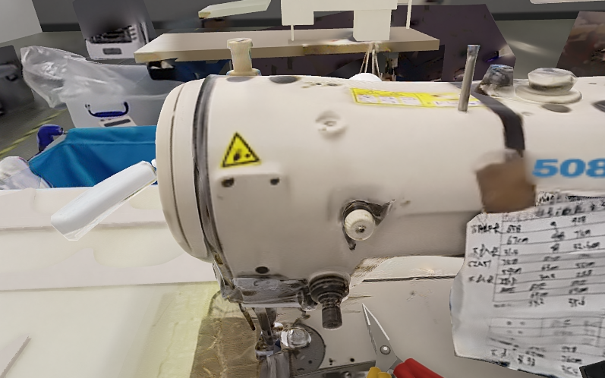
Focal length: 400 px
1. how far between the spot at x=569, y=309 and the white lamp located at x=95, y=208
0.340 m.
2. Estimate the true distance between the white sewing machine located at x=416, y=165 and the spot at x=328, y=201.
0.052 m.
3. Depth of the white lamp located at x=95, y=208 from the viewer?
0.306 m.
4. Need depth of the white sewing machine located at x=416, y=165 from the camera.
0.214 m.
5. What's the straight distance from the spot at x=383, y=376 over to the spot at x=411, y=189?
0.188 m.
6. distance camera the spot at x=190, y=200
0.221 m.
